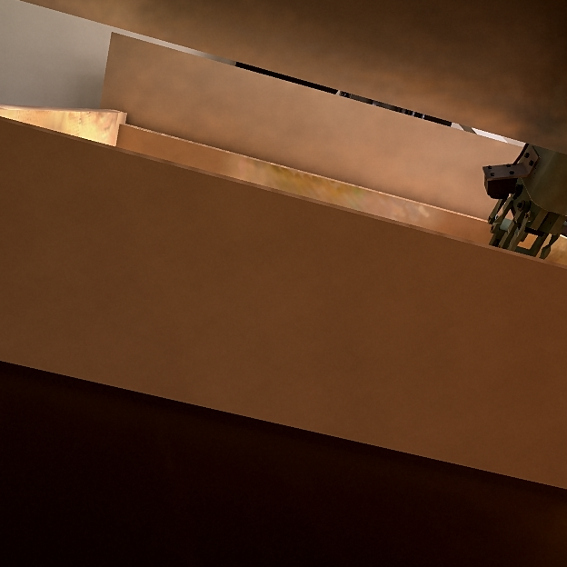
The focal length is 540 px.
In terms of distance to the camera, between the spot at pixel x=515, y=4 and the spot at pixel x=174, y=20 the larger belongs to the spot at pixel x=174, y=20.
In terms of distance to the camera, between the spot at pixel x=18, y=489 and the spot at pixel x=537, y=415 the larger belongs to the spot at pixel x=537, y=415.
In terms of distance to the camera, between the spot at pixel x=482, y=24 and the spot at pixel x=300, y=377 the larger belongs to the spot at pixel x=300, y=377.
Taking depth into account, the spot at pixel x=482, y=24 and the spot at pixel x=18, y=489 are twenty-four centimetres apart.
In this image, the depth of the spot at pixel x=323, y=380 is roughly thirty-one centimetres.
The vector from the spot at pixel x=174, y=20 to the spot at pixel x=537, y=415 has a length of twenty-eight centimetres.
